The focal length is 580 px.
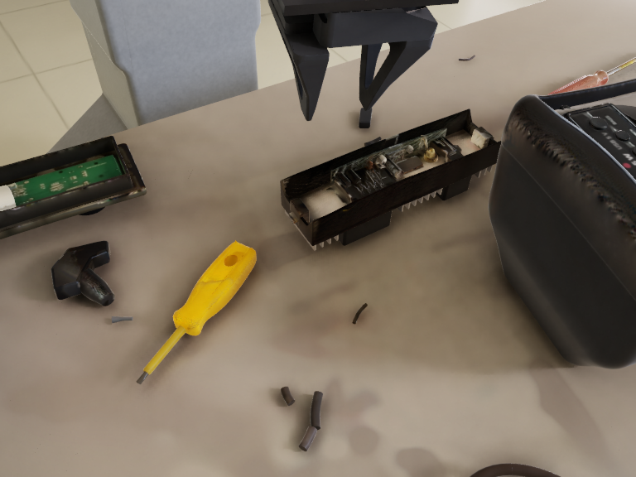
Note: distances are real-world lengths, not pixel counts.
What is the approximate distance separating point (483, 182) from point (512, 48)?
0.215 m

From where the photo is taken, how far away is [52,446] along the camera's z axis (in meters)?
0.322

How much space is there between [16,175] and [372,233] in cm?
26.4

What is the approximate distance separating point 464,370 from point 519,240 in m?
0.086

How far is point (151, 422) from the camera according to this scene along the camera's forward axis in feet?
1.089

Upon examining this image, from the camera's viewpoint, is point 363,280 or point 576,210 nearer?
point 576,210

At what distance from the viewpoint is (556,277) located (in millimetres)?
329

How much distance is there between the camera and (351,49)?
2.067 m

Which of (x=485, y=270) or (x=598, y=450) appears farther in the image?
(x=485, y=270)

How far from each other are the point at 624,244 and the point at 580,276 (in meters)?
0.041

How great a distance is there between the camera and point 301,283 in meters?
0.399

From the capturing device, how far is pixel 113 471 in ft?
1.028

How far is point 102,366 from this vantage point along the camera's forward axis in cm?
35.5

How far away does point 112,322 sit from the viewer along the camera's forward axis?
1.222ft

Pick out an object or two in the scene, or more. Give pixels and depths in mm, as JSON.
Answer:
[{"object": "yellow screwdriver", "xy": [215, 291], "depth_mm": 370}, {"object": "black connector", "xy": [79, 259], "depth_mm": 388}, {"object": "dark insulation scraps", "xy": [315, 400], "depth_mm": 336}]

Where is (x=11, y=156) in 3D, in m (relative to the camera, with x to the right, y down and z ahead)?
(-0.869, -0.233, 1.655)

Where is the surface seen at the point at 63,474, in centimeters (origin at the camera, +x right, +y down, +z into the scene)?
(-13.6, 12.6, 31.2)

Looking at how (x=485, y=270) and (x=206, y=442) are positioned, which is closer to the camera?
(x=206, y=442)
